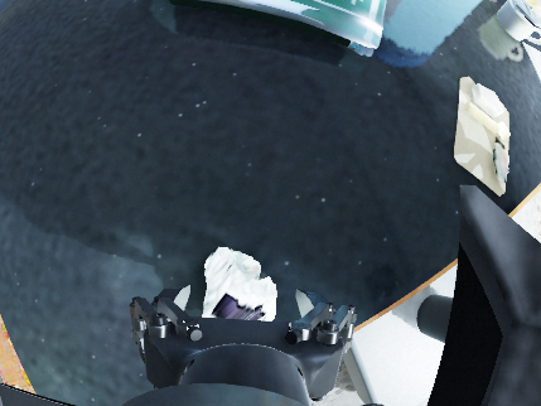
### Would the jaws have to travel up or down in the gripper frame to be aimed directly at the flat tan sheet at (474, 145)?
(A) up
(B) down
A

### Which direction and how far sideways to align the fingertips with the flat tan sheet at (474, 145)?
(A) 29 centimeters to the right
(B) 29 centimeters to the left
A

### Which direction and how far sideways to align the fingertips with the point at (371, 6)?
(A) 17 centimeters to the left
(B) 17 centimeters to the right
B

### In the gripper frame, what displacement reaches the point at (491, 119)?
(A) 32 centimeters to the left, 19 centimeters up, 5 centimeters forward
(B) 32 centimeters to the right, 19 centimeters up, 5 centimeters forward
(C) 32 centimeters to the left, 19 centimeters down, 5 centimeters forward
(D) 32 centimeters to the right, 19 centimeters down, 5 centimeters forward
B

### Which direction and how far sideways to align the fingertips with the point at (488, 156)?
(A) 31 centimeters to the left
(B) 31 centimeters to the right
B

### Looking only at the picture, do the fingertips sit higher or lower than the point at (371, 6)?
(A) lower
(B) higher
A

